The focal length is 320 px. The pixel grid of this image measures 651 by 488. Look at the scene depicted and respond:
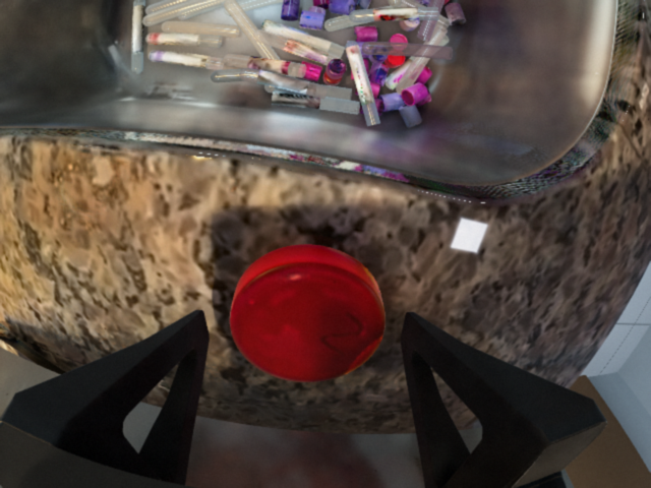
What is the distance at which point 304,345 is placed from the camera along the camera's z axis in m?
0.117

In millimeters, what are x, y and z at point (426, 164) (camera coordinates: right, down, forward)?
(48, -38, 145)

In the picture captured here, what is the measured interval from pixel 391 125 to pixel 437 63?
0.266 ft

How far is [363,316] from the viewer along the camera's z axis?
11.3 centimetres

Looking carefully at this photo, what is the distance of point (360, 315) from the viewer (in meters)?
0.112

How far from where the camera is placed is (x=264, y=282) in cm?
10.4

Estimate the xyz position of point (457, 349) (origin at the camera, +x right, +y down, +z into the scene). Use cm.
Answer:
(3.5, 2.8, 7.7)

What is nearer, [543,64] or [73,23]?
[543,64]

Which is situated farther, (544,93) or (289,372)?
(544,93)

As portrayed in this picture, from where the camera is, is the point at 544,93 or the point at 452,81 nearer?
the point at 544,93

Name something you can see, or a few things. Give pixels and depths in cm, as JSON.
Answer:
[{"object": "sample tube", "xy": [232, 61], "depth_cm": 24.3}]

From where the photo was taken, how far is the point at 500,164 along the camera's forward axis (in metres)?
0.137

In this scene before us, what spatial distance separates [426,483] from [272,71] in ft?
0.948

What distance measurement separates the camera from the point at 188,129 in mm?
117

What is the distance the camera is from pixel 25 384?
101mm

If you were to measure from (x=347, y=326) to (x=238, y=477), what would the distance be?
78mm

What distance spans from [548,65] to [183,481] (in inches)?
10.50

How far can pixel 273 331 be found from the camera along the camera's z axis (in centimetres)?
11.4
